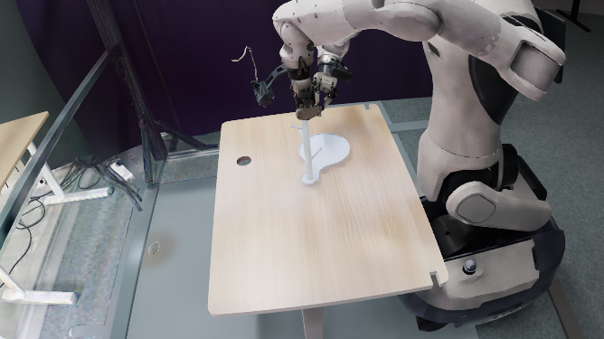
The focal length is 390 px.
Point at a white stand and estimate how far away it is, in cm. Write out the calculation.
Position in the image: (334, 152)
Edges: (299, 155), (348, 144)
Size in pixels = sqrt((348 - 299)**2 + (155 - 144)**2) = 50 px
True size ~ 17.0 cm
Distance = focal length * true size / size in pixels = 390 * 17.0 / 50 = 132.6 cm
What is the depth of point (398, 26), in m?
0.577
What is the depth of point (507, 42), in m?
0.546
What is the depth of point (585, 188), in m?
1.639
